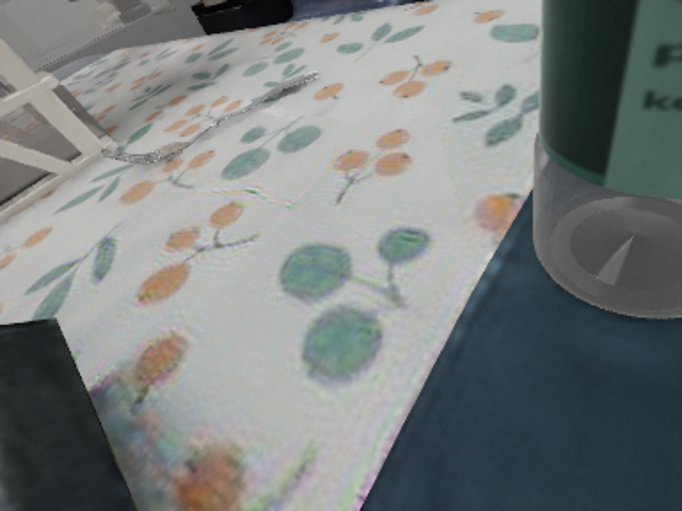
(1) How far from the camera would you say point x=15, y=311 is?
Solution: 224 millimeters from the camera.
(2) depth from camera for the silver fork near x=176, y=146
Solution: Looks like 307 millimeters.
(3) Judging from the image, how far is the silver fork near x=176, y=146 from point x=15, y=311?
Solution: That's roughly 155 millimeters.
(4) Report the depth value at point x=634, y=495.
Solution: It's 74 millimeters away.
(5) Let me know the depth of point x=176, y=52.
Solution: Approximately 574 millimeters.
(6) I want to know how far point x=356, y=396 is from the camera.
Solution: I'd estimate 113 millimeters.
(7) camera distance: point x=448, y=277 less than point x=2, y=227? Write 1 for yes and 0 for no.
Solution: 1
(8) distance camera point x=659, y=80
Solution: Depth: 53 millimeters.
